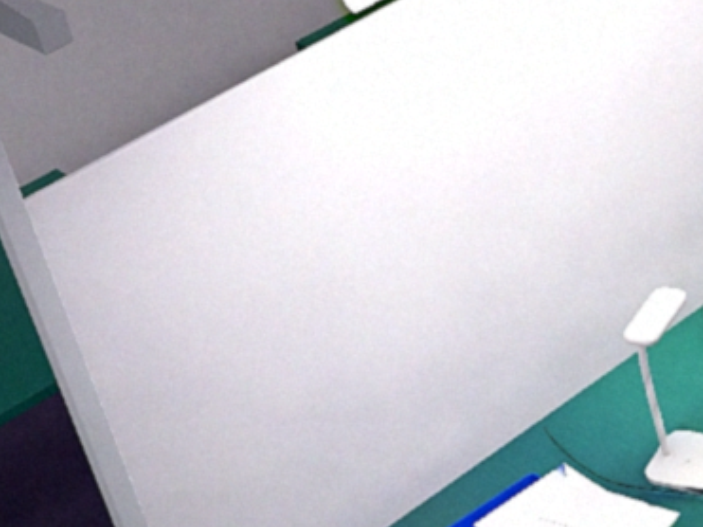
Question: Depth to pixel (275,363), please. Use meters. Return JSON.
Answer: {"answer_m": 2.77}

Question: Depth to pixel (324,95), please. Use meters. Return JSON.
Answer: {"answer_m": 2.66}

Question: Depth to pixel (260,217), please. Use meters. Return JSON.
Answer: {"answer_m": 2.66}

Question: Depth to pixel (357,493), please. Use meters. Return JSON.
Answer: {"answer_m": 2.96}

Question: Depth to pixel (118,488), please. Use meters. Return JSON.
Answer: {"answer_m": 2.64}

